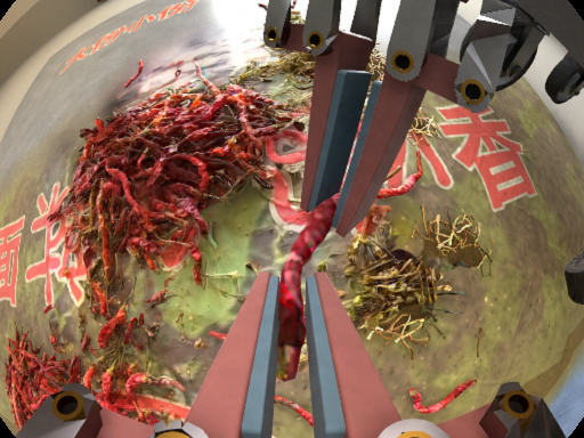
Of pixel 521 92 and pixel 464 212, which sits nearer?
pixel 464 212

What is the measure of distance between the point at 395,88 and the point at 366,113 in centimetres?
1.3

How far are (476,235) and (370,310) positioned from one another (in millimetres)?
167

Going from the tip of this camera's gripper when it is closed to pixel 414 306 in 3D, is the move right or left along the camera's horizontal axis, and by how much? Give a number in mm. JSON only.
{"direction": "right", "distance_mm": 124}

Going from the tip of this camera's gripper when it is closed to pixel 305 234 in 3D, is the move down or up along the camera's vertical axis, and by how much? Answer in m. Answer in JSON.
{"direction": "up", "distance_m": 0.024}

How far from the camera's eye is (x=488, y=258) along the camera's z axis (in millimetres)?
227

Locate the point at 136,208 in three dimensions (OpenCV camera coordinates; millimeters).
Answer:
(-173, -12, 232)

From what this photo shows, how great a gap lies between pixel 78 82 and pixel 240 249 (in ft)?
2.193

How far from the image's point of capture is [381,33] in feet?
1.255

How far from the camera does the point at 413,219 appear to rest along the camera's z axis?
0.813 feet

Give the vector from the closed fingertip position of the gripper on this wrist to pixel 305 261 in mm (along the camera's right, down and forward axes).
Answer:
(4, -14, 3)

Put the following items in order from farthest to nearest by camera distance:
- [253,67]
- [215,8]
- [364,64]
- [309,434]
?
1. [215,8]
2. [253,67]
3. [309,434]
4. [364,64]

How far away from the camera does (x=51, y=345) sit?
19.4cm

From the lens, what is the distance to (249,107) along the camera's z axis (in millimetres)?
290

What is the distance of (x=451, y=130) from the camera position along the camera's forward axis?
0.959 feet

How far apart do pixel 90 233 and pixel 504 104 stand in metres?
0.749

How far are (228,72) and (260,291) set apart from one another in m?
0.385

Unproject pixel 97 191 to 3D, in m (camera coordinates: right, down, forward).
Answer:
(-0.265, -0.038, 0.255)

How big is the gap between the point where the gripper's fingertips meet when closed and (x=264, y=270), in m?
0.157

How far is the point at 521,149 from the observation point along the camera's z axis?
284 millimetres

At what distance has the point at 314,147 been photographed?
0.280 ft

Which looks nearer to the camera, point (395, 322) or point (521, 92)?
point (395, 322)

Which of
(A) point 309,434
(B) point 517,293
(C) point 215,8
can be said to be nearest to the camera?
(A) point 309,434

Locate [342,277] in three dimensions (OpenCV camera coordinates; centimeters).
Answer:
(5.0, 5.7, 22.9)

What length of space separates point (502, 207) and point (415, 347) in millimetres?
228

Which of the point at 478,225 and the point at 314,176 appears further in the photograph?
the point at 478,225

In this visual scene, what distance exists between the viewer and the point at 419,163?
263mm
